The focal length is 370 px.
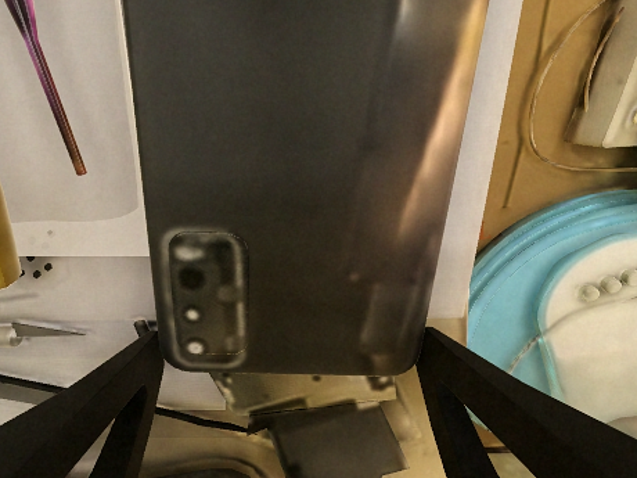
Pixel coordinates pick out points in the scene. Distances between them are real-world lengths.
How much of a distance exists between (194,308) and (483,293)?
1.058 ft

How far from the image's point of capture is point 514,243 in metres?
0.35

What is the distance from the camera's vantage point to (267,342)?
0.11 m

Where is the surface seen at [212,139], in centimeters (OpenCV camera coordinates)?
(-2.5, -2.3, 8.2)

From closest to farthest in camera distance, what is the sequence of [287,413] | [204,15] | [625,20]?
[204,15] → [287,413] → [625,20]

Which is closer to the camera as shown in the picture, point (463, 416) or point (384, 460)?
point (463, 416)

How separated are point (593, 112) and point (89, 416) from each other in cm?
37.1

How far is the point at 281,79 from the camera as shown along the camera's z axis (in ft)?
0.26

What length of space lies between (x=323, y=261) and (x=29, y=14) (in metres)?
0.09

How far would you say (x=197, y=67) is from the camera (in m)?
0.08

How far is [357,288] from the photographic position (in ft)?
0.33

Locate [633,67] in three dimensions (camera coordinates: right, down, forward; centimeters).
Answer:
(21.9, -12.2, 28.2)

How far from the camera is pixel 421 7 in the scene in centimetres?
7.6

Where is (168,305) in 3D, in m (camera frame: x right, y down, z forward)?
(-0.041, 0.018, 0.098)

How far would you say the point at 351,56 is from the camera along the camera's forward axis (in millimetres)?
79

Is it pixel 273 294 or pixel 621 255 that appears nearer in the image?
pixel 273 294

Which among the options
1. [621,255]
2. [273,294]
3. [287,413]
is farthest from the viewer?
[621,255]

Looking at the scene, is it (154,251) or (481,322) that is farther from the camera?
(481,322)

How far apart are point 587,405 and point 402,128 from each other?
1.301 ft

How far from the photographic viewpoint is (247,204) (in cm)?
8.9

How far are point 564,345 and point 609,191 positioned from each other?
0.14m

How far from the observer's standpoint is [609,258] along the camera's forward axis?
1.103 feet
